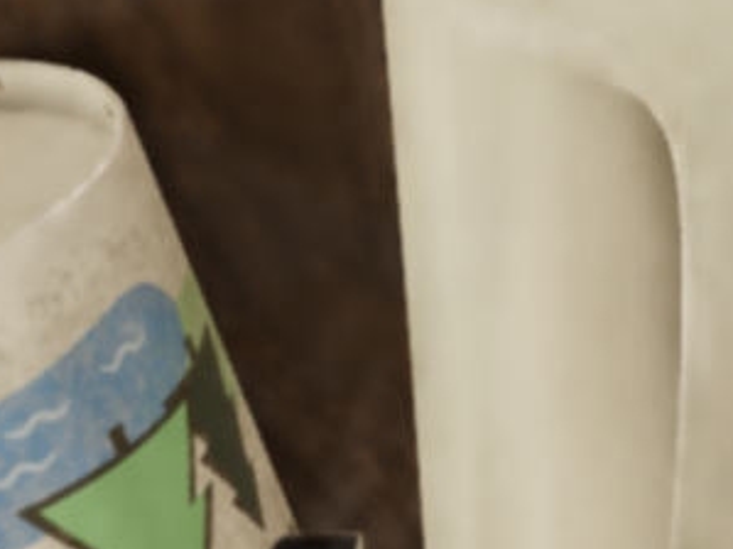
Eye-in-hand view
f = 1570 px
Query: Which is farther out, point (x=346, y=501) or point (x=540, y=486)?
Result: point (x=346, y=501)
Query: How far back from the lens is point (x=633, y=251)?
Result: 12.5 cm
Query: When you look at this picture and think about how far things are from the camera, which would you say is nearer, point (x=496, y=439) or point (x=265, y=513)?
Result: point (x=496, y=439)
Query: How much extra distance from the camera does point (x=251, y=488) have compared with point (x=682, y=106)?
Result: 9.1 cm
